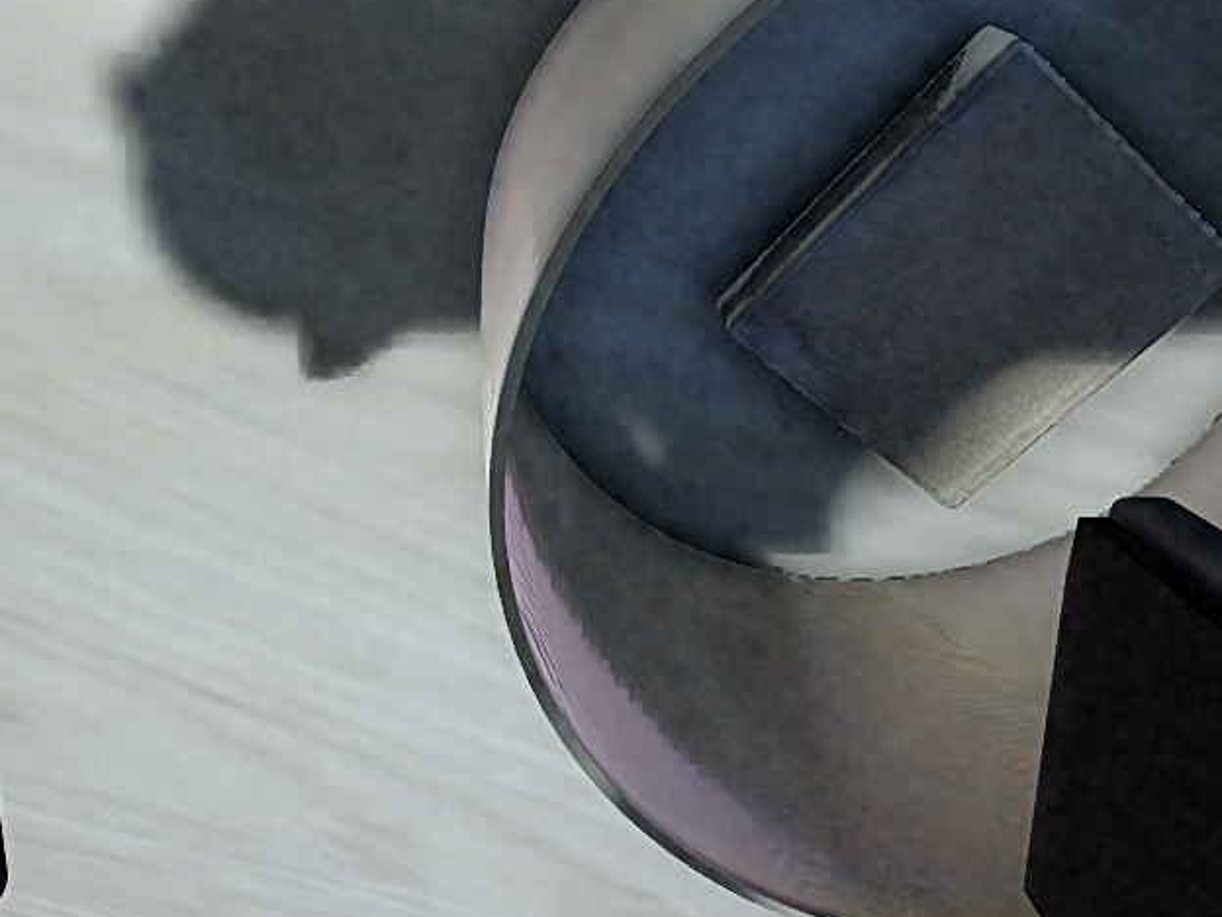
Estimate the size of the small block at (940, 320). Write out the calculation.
True size: about 4.8 cm
Edge pixels: (838, 422), (1124, 137)
Size in pixels = sqrt((1124 - 838)^2 + (422 - 137)^2) = 404 px
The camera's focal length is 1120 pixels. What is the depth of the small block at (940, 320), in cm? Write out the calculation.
Distance = focal length * true size / size in pixels = 1120 * 4.8 / 404 = 13.3 cm
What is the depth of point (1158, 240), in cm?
13.9
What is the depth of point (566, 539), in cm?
14.1
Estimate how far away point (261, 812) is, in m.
0.196
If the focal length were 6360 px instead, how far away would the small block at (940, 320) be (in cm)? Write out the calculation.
Distance = focal length * true size / size in pixels = 6360 * 4.8 / 404 = 75.6 cm
